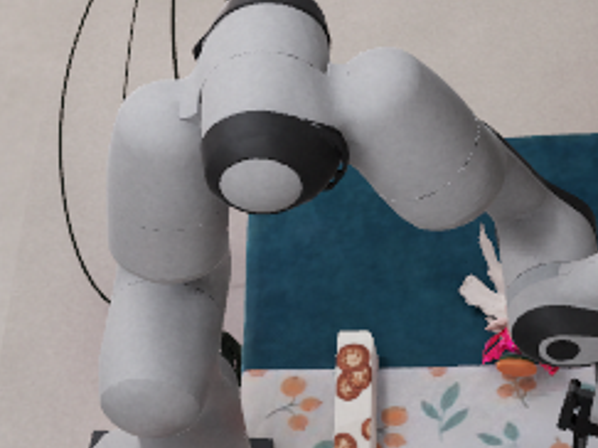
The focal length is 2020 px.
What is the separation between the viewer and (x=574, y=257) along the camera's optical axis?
6.296 ft

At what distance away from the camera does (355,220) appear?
2483 millimetres

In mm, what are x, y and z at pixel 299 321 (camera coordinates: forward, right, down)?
(2390, 0, 114)

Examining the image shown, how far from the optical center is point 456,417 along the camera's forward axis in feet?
7.483

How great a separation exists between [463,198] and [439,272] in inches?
26.73

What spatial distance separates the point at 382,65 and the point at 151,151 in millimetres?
210

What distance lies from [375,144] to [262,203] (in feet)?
0.364

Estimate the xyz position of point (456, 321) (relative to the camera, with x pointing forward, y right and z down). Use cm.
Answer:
(236.9, 18.4, 11.4)

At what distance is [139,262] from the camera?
5.989ft

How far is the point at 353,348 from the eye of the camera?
7.553ft

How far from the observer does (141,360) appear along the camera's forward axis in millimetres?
1873

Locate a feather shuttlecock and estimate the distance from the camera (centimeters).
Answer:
(513, 365), 226.9 centimeters

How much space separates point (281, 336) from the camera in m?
2.379

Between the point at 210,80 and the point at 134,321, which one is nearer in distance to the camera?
the point at 210,80

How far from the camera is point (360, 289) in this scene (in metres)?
2.413

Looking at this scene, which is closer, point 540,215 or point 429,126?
point 429,126

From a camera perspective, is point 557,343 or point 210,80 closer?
point 210,80

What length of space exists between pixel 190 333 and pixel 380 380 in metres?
0.473
